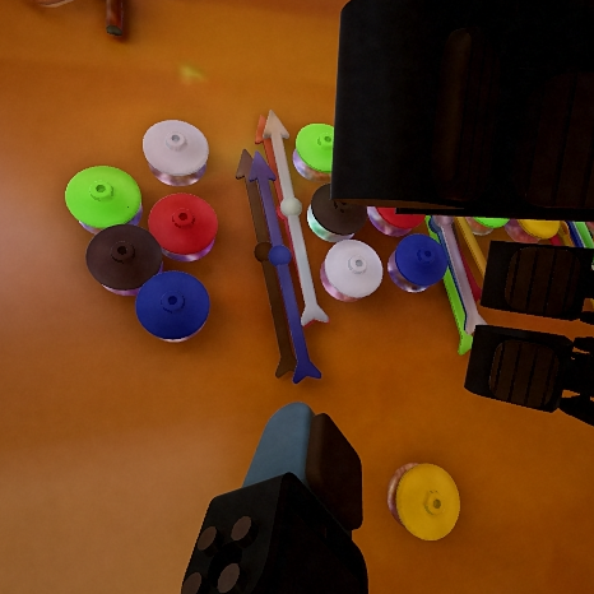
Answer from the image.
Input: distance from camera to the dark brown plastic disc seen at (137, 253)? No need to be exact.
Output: About 14 centimeters from the camera.
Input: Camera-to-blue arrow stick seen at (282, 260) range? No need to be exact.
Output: Close to 15 centimeters.
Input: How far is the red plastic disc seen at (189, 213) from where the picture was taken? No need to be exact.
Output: Estimated at 14 centimeters.
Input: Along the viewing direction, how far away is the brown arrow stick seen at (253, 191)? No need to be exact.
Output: Its depth is about 16 centimeters.
